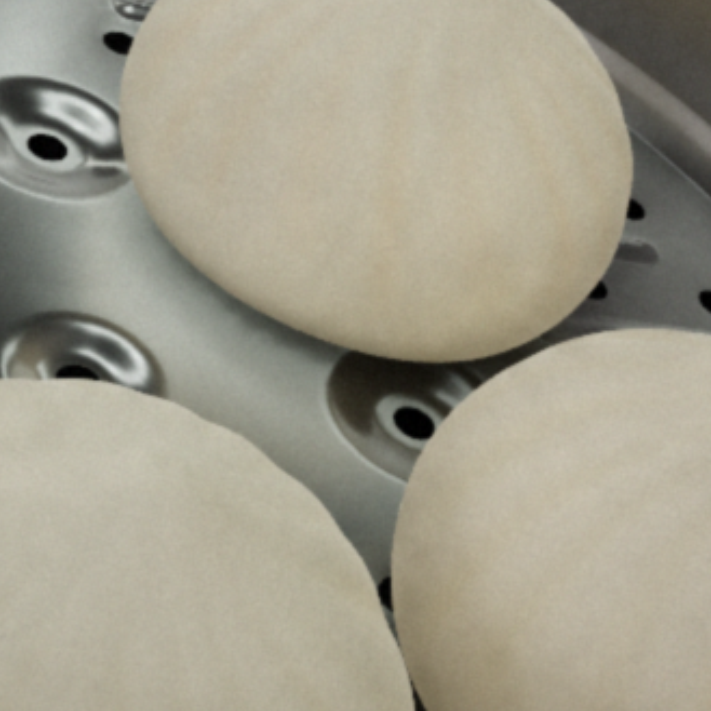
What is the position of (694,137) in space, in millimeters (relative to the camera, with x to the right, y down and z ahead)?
(63, -40, 350)

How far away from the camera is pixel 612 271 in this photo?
321 millimetres

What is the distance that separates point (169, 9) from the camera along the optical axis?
0.284 m

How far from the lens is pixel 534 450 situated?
0.227 metres

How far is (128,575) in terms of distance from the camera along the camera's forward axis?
0.168 m

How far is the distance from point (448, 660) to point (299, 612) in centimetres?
4.8

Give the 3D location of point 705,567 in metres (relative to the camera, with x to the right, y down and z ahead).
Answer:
(0.039, 0.024, 0.212)

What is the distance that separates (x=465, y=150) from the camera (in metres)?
0.265

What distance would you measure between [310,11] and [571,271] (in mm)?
55

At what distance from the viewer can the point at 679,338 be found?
244mm

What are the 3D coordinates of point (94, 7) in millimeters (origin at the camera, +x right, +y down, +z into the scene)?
(-46, -61, 323)

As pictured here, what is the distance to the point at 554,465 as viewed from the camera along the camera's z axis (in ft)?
0.734

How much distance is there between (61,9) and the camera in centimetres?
31.9

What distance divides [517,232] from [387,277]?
0.066ft

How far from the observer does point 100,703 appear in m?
0.164
